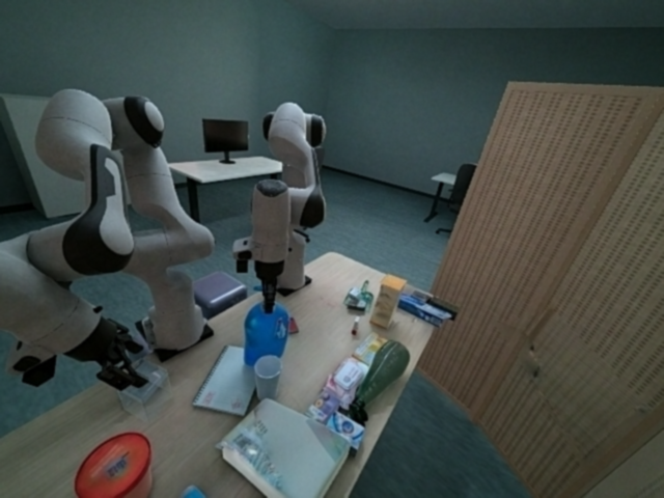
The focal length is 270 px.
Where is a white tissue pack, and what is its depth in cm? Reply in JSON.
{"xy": [312, 450], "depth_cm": 62.4}
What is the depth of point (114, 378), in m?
0.485
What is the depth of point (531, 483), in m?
1.292
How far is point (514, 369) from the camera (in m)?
1.378
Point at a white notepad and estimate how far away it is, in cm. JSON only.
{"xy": [236, 391], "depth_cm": 78.8}
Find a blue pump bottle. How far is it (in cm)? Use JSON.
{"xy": [268, 338], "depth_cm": 78.7}
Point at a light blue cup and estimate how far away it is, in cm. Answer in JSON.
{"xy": [261, 367], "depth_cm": 78.8}
